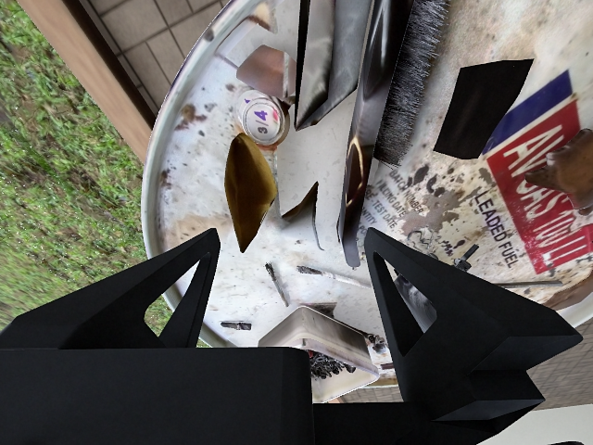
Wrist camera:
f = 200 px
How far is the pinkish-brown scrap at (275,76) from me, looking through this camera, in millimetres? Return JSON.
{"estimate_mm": 137}
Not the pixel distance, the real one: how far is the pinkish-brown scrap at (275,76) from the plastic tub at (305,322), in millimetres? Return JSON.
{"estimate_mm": 259}
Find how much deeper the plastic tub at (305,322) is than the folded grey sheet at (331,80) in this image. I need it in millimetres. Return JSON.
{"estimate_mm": 120}
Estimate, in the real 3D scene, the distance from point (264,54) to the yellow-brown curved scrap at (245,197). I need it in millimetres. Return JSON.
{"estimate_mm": 98}
